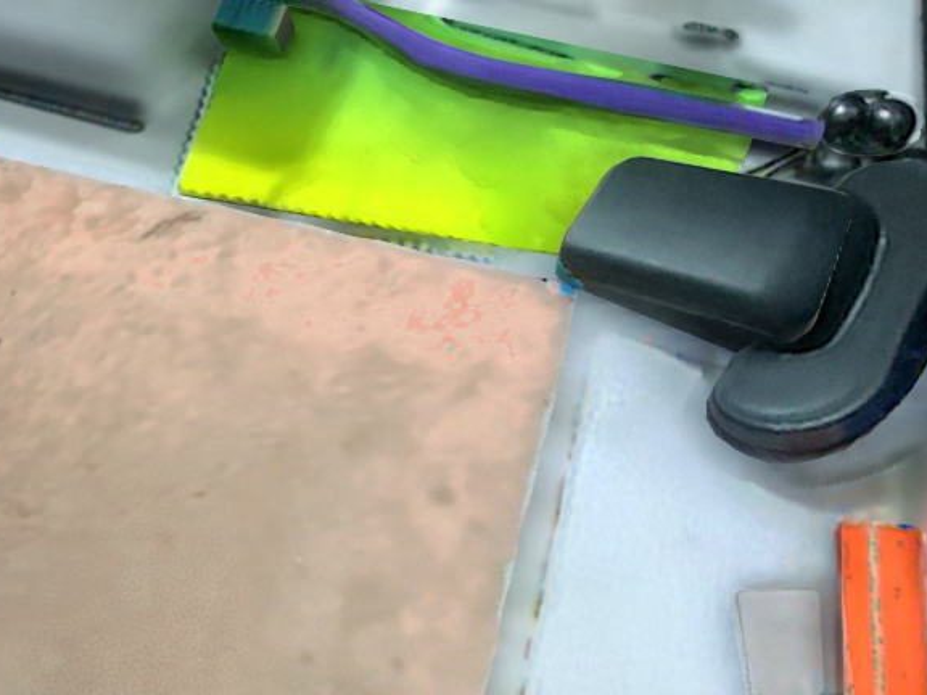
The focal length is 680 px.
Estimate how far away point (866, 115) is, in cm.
18.6
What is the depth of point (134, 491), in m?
0.170
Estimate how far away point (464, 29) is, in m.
0.209
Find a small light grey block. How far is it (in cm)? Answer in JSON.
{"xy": [773, 644], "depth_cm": 16.0}
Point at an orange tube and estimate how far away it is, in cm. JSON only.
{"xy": [895, 568], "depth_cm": 15.4}
